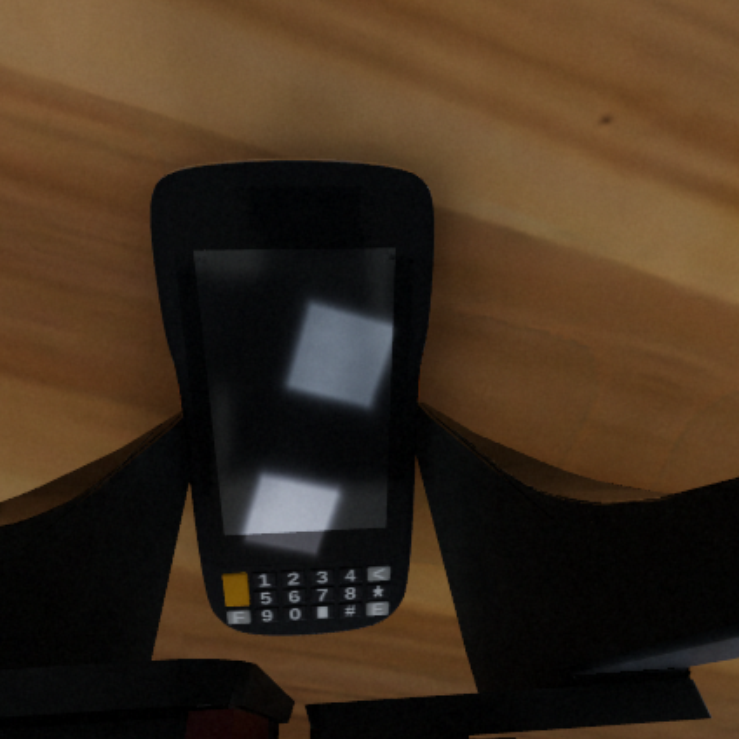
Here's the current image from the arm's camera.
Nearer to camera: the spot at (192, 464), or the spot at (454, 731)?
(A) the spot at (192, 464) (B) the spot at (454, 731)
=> B
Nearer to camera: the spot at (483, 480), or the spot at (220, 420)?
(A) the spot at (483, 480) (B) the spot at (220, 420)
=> A
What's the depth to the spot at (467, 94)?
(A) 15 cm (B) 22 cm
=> A
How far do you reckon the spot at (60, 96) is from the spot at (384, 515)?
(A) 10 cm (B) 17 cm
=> B
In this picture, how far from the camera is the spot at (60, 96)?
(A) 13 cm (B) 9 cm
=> A
